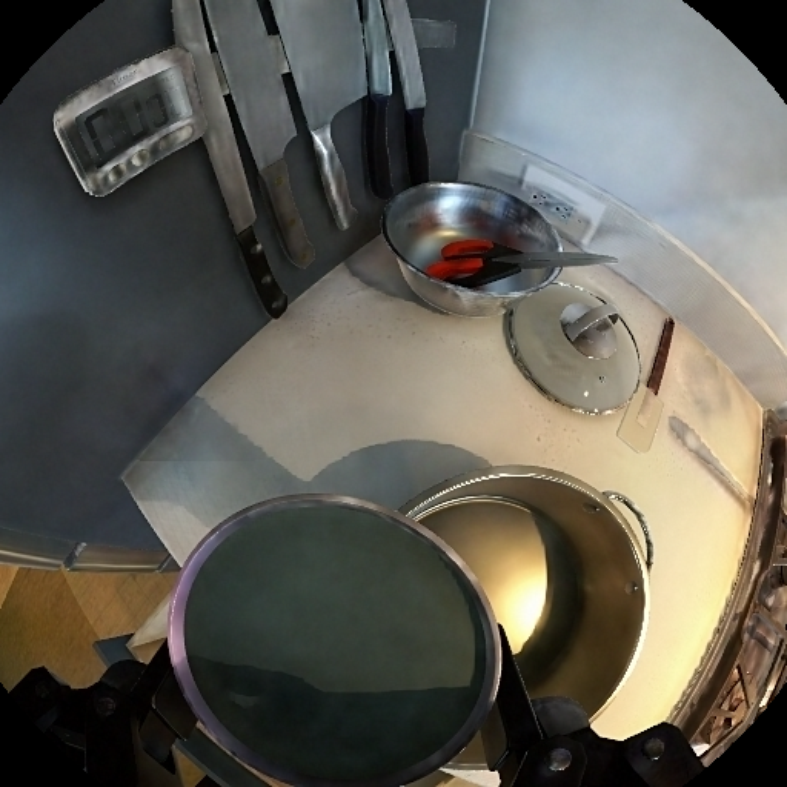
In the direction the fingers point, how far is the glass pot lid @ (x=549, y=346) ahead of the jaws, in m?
0.25 metres
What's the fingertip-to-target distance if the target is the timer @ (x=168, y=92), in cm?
25 centimetres
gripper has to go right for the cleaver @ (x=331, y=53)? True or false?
False
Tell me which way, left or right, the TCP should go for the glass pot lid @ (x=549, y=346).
Right
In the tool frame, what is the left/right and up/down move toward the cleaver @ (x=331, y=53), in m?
Left by 0.03 metres, up by 0.31 metres
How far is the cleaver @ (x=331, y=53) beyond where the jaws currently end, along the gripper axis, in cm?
12 centimetres
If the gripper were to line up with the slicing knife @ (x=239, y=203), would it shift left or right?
Left
